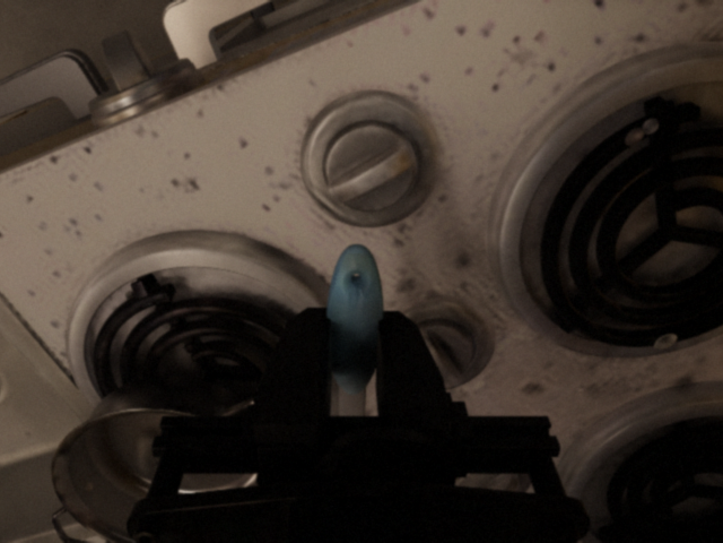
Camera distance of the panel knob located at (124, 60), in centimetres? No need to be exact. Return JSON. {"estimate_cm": 23}
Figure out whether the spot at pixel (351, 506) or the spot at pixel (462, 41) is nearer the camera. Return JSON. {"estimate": "spot at pixel (351, 506)"}
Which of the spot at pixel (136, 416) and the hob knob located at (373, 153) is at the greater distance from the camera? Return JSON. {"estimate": "spot at pixel (136, 416)"}
